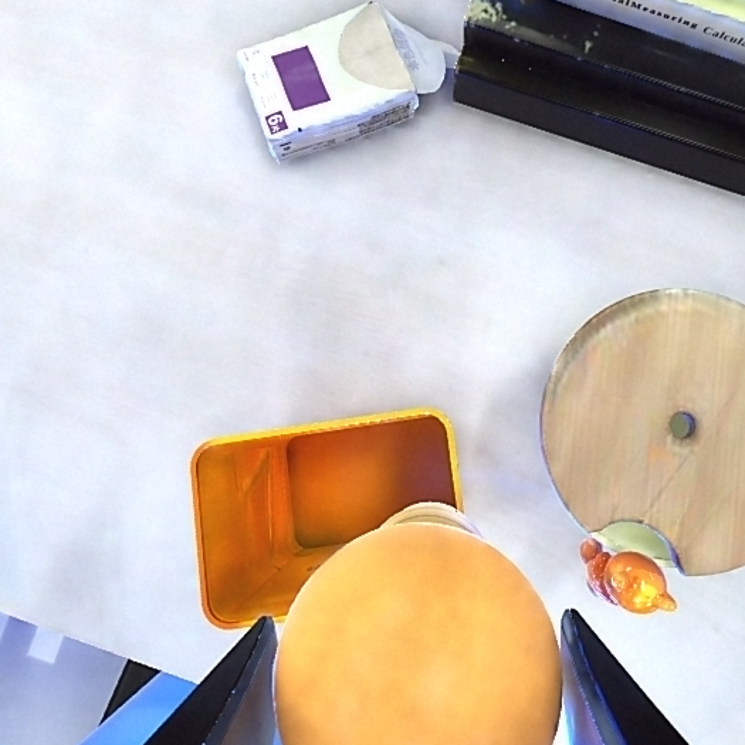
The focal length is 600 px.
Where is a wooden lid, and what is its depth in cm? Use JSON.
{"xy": [613, 460], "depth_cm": 22.2}
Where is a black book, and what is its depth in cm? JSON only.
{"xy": [514, 97], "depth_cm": 29.9}
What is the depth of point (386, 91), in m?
0.295
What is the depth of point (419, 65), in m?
0.305
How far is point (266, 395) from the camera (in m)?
0.309
